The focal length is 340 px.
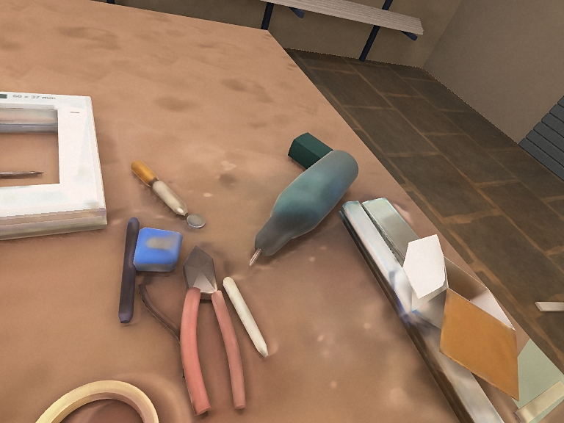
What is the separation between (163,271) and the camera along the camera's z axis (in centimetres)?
40.2

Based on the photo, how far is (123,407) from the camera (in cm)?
30.6

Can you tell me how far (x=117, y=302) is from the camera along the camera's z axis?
0.368m

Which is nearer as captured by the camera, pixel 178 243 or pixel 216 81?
pixel 178 243

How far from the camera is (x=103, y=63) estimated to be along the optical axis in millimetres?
685

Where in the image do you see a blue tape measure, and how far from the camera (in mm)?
[166,249], 400 mm

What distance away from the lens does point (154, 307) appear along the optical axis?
0.368 metres

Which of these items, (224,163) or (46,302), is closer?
(46,302)

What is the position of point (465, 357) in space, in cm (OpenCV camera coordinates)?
(18.7, 14.8, 34.7)

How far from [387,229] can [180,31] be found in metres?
0.755

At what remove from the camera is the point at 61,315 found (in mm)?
343

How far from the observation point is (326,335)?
1.365 feet

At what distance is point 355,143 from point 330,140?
6.2 centimetres

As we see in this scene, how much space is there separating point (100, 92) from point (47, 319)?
0.435 meters

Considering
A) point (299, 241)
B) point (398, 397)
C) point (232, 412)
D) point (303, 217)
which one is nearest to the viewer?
point (232, 412)

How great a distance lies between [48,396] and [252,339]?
0.623ft

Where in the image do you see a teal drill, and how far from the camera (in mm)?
(303, 194), 483 mm

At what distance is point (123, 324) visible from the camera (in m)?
0.354

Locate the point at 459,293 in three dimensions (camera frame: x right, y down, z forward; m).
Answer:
(0.256, 0.118, 0.491)

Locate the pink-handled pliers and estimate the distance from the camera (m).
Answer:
(195,274), 0.401 m

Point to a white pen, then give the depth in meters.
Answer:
(260, 346), 0.370 meters
